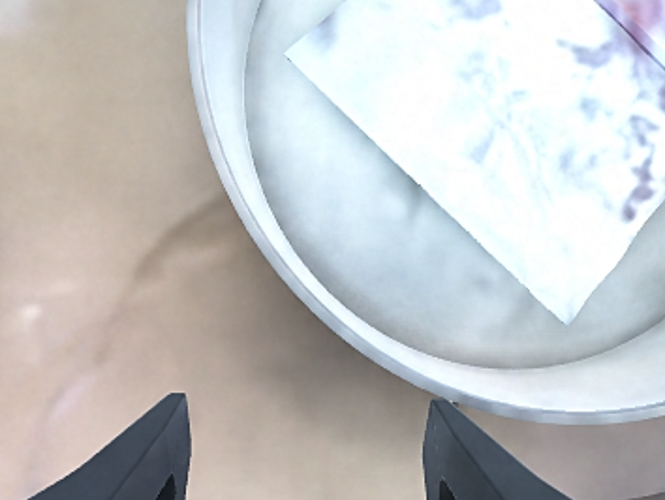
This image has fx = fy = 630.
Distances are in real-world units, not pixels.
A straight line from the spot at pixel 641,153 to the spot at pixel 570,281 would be 45 mm long.
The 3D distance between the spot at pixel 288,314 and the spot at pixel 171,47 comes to 98 mm.
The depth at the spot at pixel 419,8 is 204 mm.
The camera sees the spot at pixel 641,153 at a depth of 204 mm.
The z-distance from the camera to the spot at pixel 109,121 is 217 mm.
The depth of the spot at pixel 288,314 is 214 mm.
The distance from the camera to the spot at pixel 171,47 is 220 mm.
